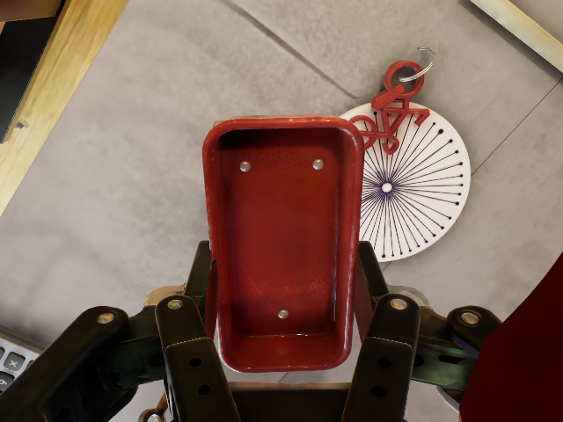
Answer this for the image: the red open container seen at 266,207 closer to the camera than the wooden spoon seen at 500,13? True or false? true
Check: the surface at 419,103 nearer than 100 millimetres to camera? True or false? false
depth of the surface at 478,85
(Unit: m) 0.298 metres
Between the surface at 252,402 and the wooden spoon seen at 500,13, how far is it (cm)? 25.0 centimetres
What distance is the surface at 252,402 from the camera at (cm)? 11.4 centimetres
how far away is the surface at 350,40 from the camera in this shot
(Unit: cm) 28.6 centimetres
